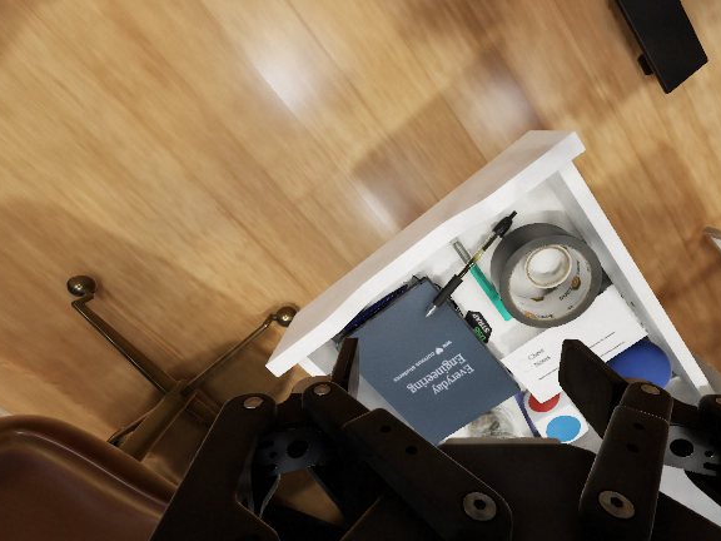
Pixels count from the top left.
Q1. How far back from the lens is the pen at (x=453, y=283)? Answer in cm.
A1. 36.4

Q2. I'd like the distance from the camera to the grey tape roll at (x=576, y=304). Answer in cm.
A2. 34.0

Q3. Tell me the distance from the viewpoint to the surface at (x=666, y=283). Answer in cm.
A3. 85.3

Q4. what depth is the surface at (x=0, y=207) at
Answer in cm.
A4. 100.1

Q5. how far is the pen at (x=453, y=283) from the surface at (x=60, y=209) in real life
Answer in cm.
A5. 103.2

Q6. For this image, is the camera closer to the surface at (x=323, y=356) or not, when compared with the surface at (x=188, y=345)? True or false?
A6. true

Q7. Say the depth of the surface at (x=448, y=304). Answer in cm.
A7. 37.8

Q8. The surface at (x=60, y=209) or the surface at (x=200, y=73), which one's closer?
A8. surface at (x=200, y=73)

